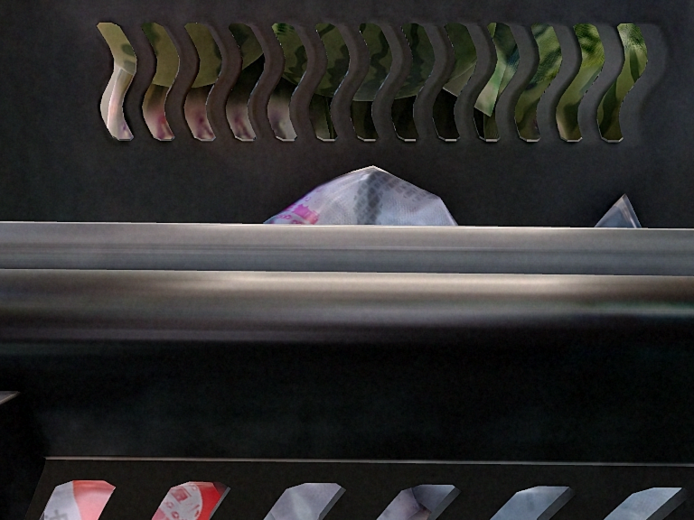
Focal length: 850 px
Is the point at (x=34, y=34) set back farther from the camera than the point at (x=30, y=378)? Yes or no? Yes.
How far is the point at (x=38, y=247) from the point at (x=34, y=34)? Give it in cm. 34.4cm.
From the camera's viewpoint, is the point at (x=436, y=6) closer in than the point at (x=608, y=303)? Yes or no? No.
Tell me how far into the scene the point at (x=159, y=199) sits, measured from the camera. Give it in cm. 46.1cm.
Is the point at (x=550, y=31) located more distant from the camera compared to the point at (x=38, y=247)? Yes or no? Yes.
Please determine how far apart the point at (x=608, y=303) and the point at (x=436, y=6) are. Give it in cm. 34.5cm.
